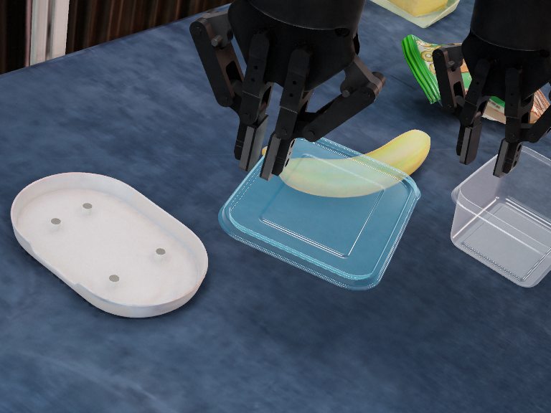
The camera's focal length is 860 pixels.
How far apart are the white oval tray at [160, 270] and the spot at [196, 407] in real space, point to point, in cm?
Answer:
Approximately 12.9 centimeters
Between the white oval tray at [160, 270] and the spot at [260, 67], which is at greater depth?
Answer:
The white oval tray at [160, 270]
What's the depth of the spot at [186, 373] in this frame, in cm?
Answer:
Approximately 58.5 centimeters
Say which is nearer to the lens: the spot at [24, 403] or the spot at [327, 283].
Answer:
The spot at [24, 403]
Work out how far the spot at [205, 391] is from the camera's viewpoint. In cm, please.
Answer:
Approximately 57.6 centimeters
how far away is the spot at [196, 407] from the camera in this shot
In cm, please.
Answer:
Approximately 56.5 centimeters
